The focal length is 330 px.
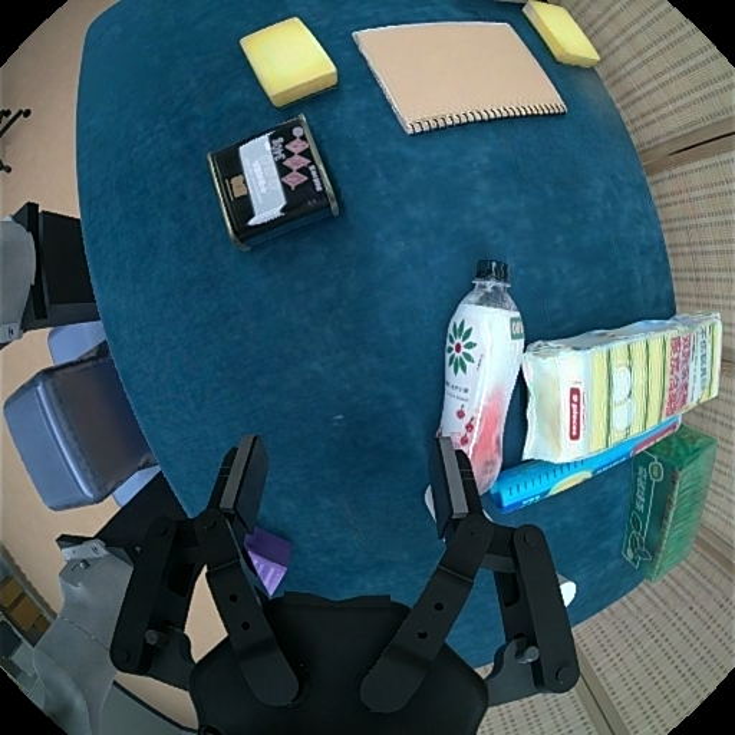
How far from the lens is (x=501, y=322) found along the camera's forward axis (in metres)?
0.24

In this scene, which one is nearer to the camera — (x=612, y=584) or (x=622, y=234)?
(x=622, y=234)

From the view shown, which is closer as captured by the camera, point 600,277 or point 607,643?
point 600,277

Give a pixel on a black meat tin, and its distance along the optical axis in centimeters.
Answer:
(293, 175), 22.4 centimeters

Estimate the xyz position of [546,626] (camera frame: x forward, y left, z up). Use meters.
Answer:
(0.063, -0.051, -0.074)

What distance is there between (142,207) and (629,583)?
100.9cm

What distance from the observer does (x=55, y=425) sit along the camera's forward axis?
0.942ft

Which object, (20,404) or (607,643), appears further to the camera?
(607,643)

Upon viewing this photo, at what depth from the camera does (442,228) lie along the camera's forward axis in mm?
281

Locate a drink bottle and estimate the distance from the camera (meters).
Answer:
(480,401), 0.251 meters

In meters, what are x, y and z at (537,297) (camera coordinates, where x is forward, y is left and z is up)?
(0.297, -0.173, 0.071)

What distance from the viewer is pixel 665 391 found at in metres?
0.25

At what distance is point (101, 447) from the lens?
35.2 cm

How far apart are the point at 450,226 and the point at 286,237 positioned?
15.3 cm

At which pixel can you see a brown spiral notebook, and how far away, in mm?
[434, 68], 232 mm

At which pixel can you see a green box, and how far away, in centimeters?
[671, 539], 27.1 centimeters

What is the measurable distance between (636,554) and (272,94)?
777mm

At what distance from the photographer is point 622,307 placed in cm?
30.2

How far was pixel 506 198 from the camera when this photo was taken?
0.907ft

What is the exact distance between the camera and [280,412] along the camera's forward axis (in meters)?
0.31

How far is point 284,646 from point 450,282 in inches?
11.54
